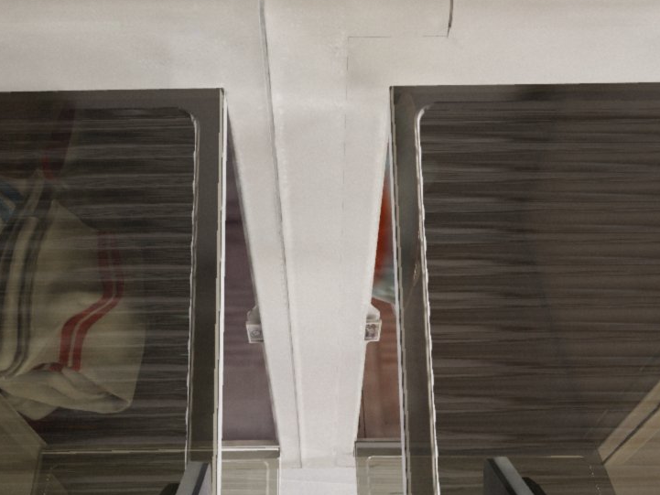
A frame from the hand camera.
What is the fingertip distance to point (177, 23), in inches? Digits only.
6.3
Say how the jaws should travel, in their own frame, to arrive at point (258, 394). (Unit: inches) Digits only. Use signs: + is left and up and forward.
(2.6, -5.0, 14.9)
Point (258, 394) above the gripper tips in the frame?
yes
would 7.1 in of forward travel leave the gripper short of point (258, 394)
yes
